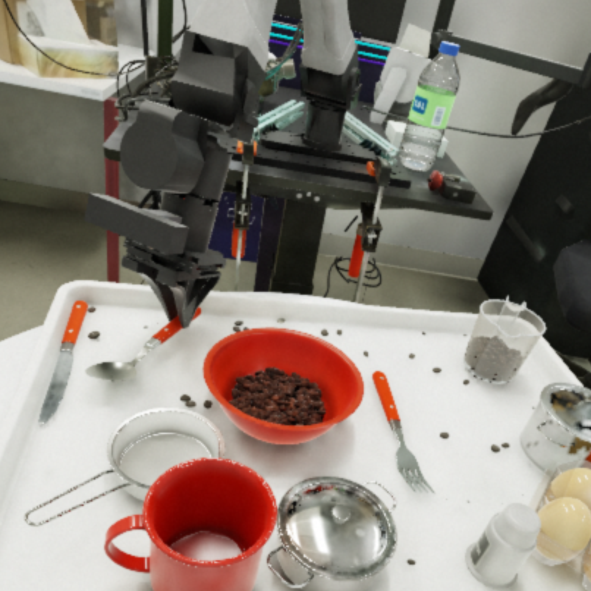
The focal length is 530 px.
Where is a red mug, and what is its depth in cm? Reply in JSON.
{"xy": [229, 534], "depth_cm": 44.1}
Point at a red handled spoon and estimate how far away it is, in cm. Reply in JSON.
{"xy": [103, 373], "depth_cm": 54.9}
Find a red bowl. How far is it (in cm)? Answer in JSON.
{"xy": [245, 358], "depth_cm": 59.1}
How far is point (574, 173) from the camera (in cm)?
199.8
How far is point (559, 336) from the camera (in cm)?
217.3
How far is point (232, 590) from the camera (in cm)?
36.8
